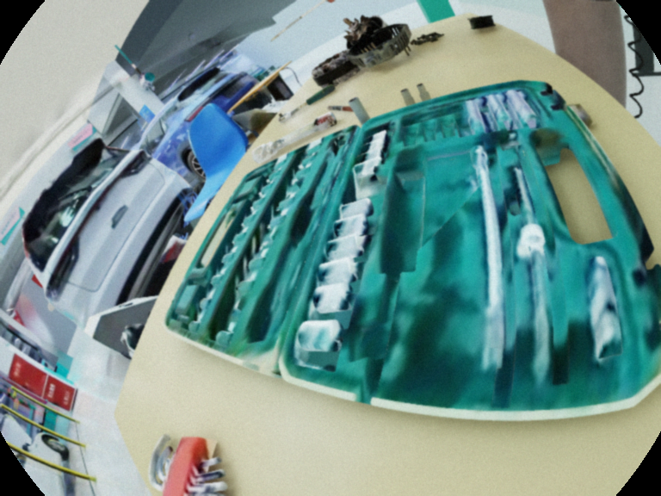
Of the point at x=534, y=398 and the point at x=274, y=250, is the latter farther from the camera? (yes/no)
Yes
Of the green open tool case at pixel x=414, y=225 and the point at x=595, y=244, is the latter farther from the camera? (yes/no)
No
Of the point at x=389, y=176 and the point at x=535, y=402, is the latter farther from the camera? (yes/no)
No
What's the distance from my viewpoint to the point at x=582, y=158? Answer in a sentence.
The camera is 3.8 in from the point at x=582, y=158.
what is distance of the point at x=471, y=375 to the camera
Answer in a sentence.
It's about 3.2 in away.
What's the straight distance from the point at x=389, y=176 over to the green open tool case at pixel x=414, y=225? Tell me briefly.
Straight line: 1.7 in.
